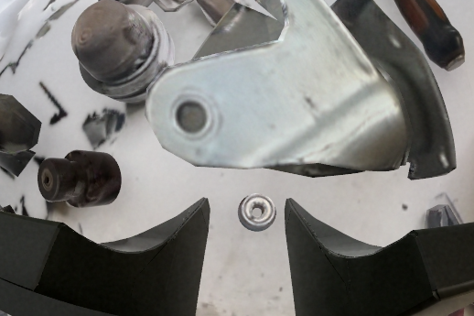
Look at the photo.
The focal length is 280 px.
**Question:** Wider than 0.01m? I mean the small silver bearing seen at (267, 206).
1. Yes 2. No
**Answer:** 1.

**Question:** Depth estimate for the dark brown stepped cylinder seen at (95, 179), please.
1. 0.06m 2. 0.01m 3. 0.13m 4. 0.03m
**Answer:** 3.

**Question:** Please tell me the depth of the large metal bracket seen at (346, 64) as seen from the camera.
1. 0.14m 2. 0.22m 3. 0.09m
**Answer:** 3.

